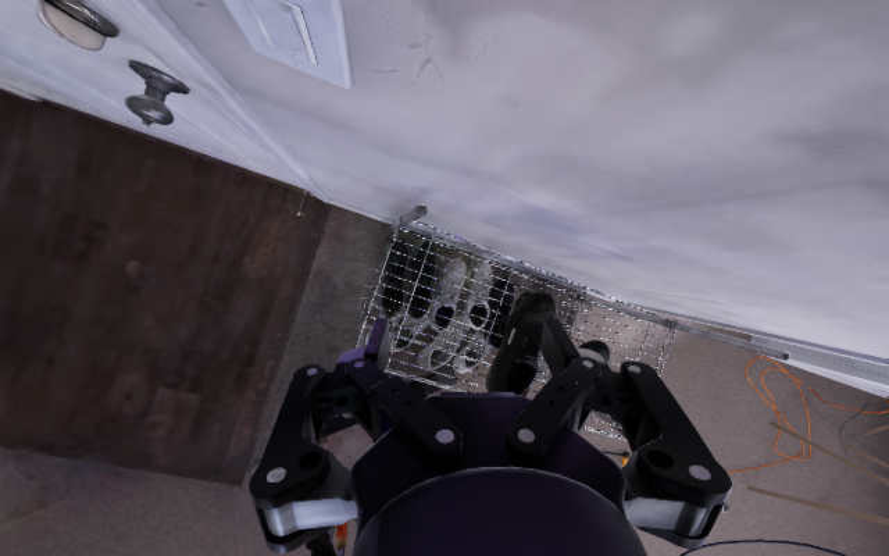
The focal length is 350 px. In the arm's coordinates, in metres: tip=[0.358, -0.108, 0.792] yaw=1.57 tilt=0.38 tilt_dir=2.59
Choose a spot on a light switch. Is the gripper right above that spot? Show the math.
Light switch: pixel (328, 64)
Where the gripper would land: (393, 263)
Gap right in the image ≈ -0.082 m
Gap up in the image ≈ 0.175 m
Image right, in the arm's axes = (cos(yaw), sin(yaw)) = (cos(1.57), sin(1.57)) = (0.001, 1.000)
Image up, in the arm's axes = (-sin(yaw), cos(yaw)) = (-1.000, 0.001)
Move = gap right · image right + gap up · image up = -0.082 · (0.001, 1.000) + 0.175 · (-1.000, 0.001) = (-0.175, -0.082) m
Target = tip + move = (0.358, -0.108) + (-0.175, -0.082) = (0.183, -0.190) m
Length of the move = √((-0.175)² + (-0.082)²) = 0.193 m
Lined up (within 0.02 m)? 0.193 ≥ 0.02, so no
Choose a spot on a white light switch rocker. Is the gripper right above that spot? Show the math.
White light switch rocker: pixel (278, 15)
Where the gripper would land: (393, 263)
Gap right in the image ≈ -0.105 m
Gap up in the image ≈ 0.179 m
Image right, in the arm's axes = (cos(yaw), sin(yaw)) = (cos(1.57), sin(1.57)) = (0.001, 1.000)
Image up, in the arm's axes = (-sin(yaw), cos(yaw)) = (-1.000, 0.001)
Move = gap right · image right + gap up · image up = -0.105 · (0.001, 1.000) + 0.179 · (-1.000, 0.001) = (-0.179, -0.105) m
Target = tip + move = (0.358, -0.108) + (-0.179, -0.105) = (0.179, -0.213) m
Length of the move = √((-0.179)² + (-0.105)²) = 0.208 m
Lined up (within 0.02 m)? 0.208 ≥ 0.02, so no
